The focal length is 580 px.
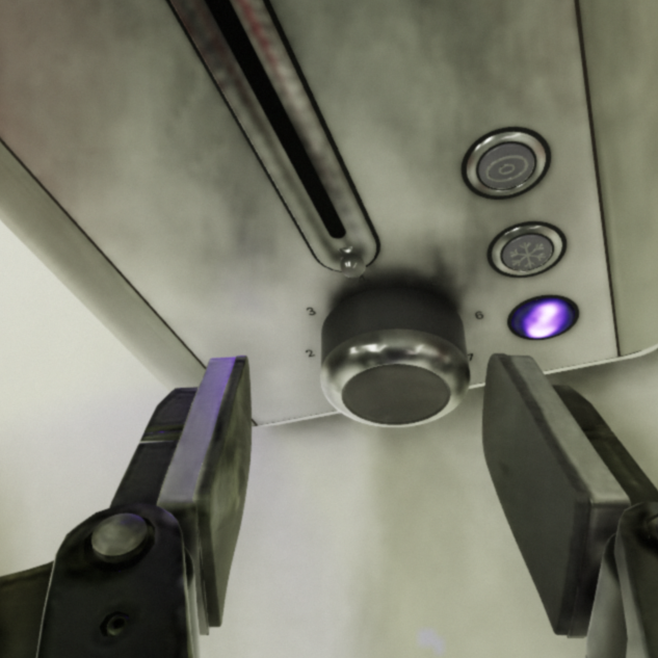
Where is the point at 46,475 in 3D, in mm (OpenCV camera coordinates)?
(-91, 46, 195)

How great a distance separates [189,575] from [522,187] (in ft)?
0.22

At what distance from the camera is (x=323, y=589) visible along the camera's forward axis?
0.468 ft

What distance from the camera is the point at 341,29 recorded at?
0.07 meters

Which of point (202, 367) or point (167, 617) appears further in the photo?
point (202, 367)

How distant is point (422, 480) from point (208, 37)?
11.3 centimetres

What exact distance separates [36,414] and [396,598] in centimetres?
14.4

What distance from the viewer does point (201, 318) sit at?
112mm

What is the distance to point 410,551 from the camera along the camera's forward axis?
0.458ft

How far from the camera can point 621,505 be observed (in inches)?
2.79

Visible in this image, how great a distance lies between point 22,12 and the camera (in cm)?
6.7

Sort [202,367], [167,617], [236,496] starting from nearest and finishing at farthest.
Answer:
[167,617] < [236,496] < [202,367]

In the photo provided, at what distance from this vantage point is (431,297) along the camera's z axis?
0.10m

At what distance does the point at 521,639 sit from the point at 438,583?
0.73 inches

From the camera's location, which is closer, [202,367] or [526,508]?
[526,508]

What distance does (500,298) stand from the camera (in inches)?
4.12

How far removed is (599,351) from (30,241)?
4.31 inches

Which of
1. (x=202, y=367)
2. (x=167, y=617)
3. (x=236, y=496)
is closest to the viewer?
(x=167, y=617)

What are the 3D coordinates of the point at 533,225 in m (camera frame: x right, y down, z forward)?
(0.032, -0.017, 0.091)

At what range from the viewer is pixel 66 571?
2.38 inches

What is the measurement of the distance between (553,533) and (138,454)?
0.06 meters

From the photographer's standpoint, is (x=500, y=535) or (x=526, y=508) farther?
(x=500, y=535)

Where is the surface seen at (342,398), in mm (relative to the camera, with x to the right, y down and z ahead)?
(2, 12, 107)
